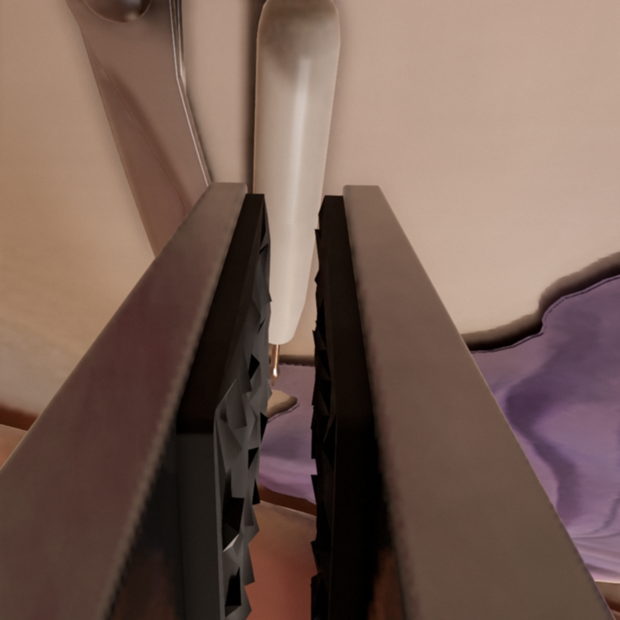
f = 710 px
How far apart are pixel x=580, y=387 and pixel x=195, y=138 in real space, point to point, in millimeters?

98mm.

How far apart are pixel x=174, y=209 and pixel x=574, y=446 in real space, point to point, in millimeters?

109mm.

How far apart are pixel x=383, y=217 and pixel x=23, y=439 in real space, point to point, in millimeters?

41mm.

In this image, which is closer: pixel x=574, y=446 or pixel x=23, y=439?

Pixel x=23, y=439.

Depth reading at pixel x=383, y=217, in millimeters?

66mm.

Is pixel x=174, y=209 or is pixel x=283, y=114 the farther one from the camera?

Pixel x=174, y=209.

How far from the camera would you say pixel x=195, y=138 is, in millimeters?

104mm.

Give me the range from the camera to pixel x=580, y=387. [millimeters]

152mm.

